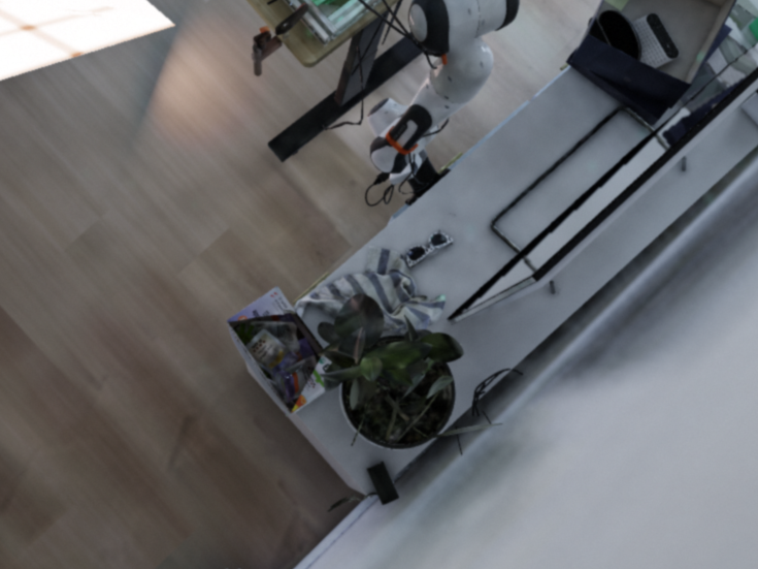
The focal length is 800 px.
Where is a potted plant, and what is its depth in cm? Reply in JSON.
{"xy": [409, 370], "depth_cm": 149.1}
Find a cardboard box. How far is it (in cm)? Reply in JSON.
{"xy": [275, 304], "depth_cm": 174.9}
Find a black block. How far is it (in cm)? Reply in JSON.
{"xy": [383, 479], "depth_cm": 180.7}
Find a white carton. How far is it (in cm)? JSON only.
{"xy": [753, 107], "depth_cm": 195.7}
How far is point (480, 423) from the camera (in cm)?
199.8
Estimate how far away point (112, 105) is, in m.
2.564
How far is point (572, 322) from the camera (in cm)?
214.4
